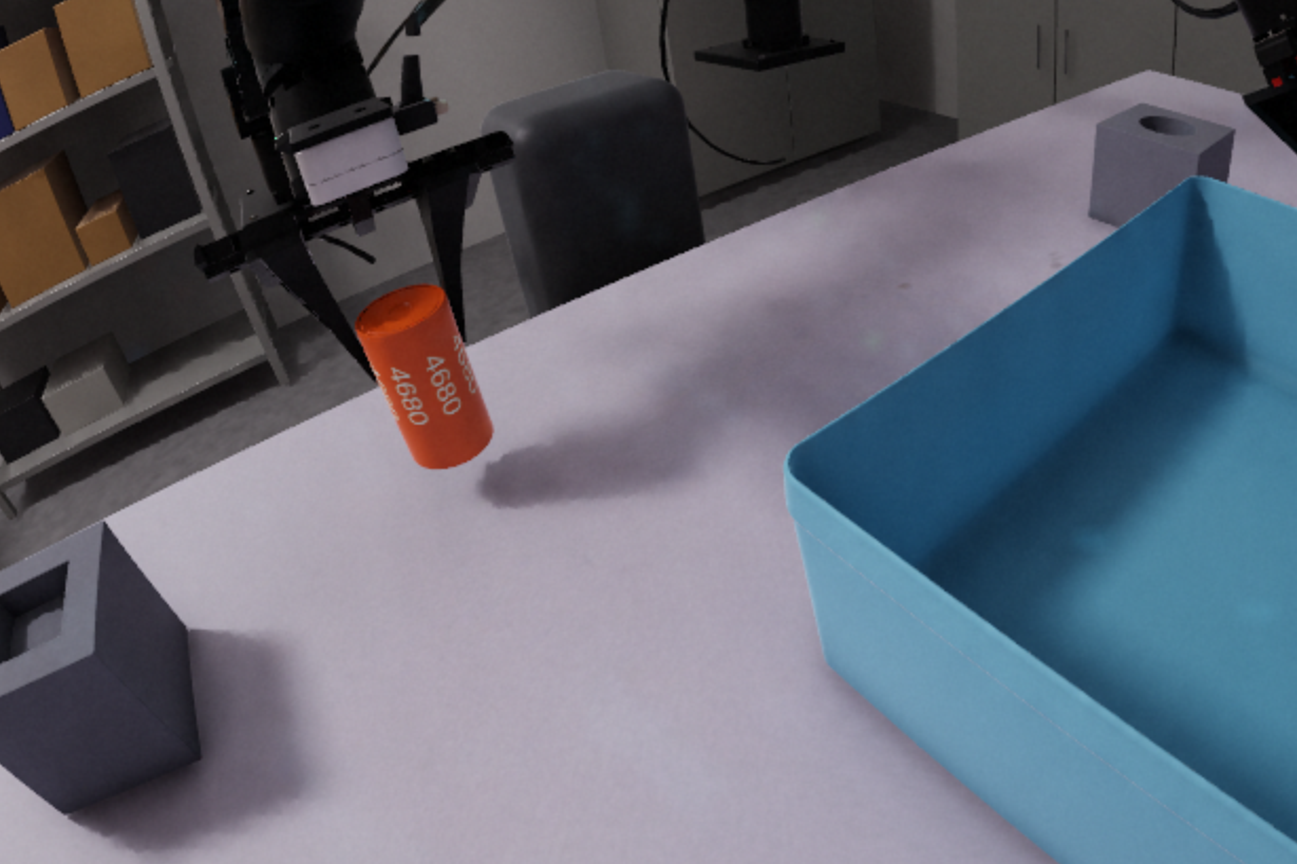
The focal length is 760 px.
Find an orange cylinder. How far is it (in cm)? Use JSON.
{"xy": [400, 328], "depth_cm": 32.2}
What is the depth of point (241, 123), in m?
0.505
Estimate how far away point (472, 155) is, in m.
0.376
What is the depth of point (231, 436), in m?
1.788
